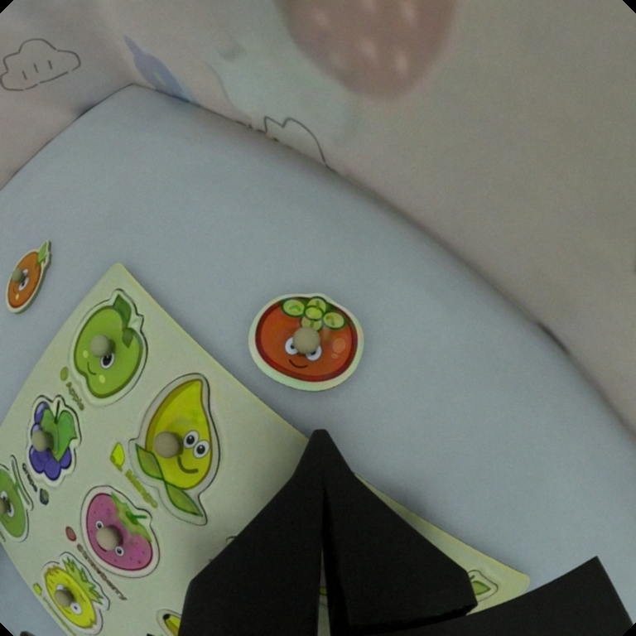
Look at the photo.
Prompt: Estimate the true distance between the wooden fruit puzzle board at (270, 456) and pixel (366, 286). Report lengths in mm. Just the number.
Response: 94

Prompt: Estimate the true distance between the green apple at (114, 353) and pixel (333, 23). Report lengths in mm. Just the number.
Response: 177

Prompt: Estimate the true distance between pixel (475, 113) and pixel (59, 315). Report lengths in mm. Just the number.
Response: 244

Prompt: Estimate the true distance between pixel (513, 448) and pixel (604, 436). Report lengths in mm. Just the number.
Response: 79

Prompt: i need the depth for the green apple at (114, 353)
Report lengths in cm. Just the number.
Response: 13.3

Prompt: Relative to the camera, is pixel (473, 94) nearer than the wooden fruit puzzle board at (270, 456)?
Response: Yes.

